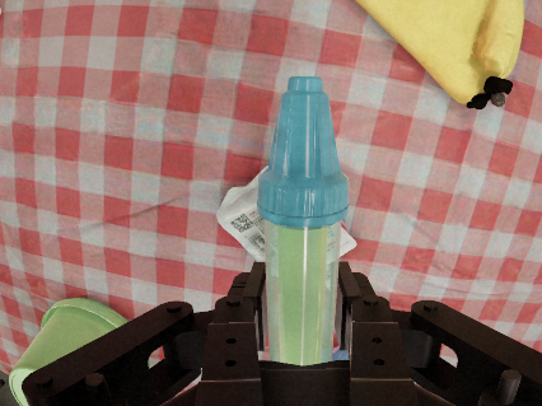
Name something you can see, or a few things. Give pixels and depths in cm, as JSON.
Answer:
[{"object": "water pump", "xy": [305, 248], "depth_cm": 11.4}]

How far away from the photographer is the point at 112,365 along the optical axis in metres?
0.079

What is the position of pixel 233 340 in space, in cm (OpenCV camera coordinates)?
(-0.9, 3.3, 8.3)

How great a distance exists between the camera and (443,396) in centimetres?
8.8

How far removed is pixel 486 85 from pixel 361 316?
242mm

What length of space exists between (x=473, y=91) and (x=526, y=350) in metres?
0.256

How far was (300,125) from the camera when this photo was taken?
10.6 cm

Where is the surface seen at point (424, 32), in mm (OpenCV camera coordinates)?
(120, -137, 252)

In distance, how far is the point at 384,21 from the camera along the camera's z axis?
0.256m

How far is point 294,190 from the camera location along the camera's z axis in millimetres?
107

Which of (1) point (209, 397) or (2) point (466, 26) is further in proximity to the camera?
(2) point (466, 26)

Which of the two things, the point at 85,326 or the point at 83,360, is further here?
the point at 85,326

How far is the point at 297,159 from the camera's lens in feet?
0.357

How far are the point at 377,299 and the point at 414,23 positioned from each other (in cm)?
23.8

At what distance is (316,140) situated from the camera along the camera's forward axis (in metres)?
0.107

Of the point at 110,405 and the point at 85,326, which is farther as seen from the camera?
the point at 85,326

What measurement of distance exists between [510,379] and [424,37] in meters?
0.266

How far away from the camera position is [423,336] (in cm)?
9.8
